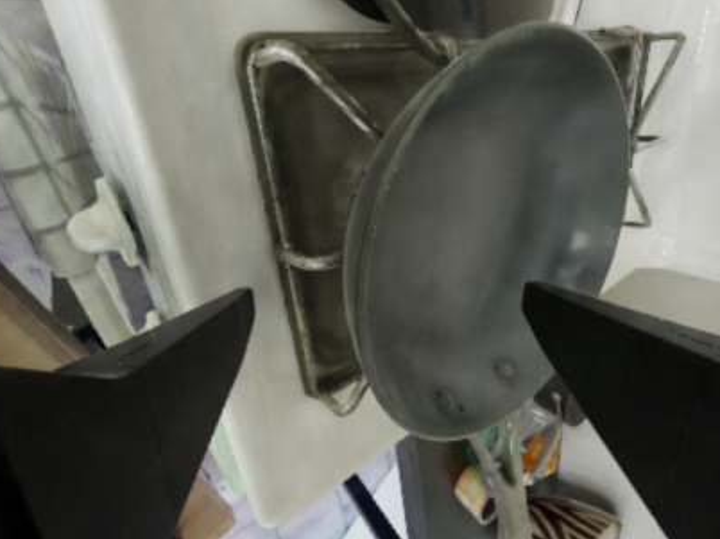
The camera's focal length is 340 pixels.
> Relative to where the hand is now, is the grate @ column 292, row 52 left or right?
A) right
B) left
B
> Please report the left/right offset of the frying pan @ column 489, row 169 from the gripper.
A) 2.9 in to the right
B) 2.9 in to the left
A
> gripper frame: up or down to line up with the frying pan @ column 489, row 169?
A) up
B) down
A
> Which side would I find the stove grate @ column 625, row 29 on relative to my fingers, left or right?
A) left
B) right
B
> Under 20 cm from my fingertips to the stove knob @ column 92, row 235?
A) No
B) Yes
B
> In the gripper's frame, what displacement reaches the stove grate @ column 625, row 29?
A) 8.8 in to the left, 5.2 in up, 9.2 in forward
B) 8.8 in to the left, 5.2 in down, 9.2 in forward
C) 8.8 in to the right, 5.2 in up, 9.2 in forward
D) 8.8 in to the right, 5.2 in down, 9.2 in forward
C
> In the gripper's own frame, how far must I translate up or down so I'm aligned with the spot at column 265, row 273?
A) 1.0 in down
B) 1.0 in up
A
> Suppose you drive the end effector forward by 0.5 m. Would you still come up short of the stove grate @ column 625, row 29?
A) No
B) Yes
A
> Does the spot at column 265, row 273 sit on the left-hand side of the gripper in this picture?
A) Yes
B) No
A
